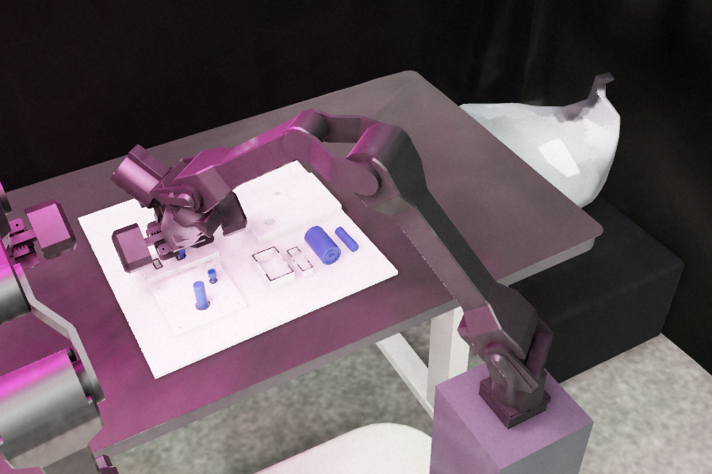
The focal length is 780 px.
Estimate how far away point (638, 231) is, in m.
2.004
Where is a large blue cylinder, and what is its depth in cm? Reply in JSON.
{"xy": [328, 253], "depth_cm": 117.4}
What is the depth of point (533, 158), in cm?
194.9
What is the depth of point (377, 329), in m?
1.095
